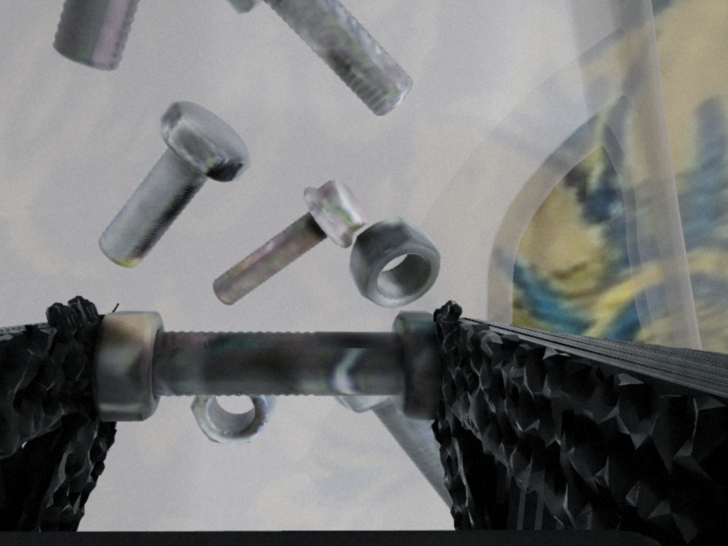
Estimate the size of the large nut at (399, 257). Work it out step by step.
Physical size ~ 1.7 cm
Edge pixels: (358, 290), (428, 236)
Apparent size = sqrt((428 - 358)**2 + (290 - 236)**2) = 88 px
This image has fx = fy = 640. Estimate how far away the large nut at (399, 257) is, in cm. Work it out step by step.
Distance = focal length * physical size / apparent size = 640 * 1.7 / 88 = 12.4 cm
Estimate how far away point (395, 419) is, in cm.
12.9
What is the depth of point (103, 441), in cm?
9.6
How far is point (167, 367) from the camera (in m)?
0.095
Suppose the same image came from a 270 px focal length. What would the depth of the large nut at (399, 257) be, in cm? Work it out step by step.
Distance = focal length * physical size / apparent size = 270 * 1.7 / 88 = 5.2 cm
